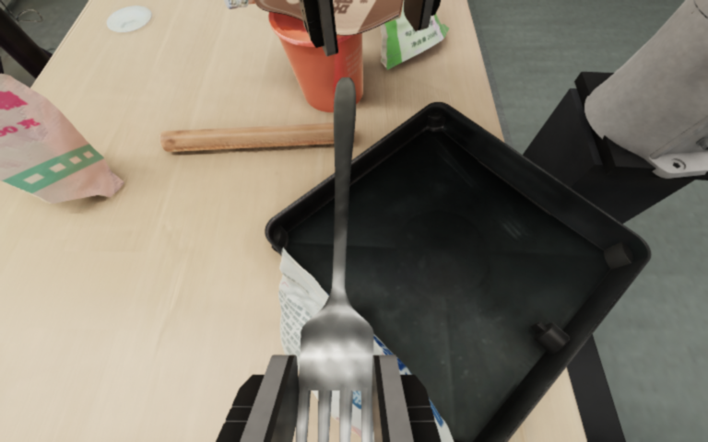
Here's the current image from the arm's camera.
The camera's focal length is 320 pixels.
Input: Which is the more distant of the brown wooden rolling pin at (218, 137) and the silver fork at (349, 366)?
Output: brown wooden rolling pin
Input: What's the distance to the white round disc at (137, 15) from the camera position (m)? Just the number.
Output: 0.561
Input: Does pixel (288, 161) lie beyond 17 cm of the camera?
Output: yes
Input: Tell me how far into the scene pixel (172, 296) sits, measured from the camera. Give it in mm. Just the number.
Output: 334
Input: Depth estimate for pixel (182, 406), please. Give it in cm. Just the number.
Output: 28.7
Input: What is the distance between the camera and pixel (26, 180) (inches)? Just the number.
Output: 12.9
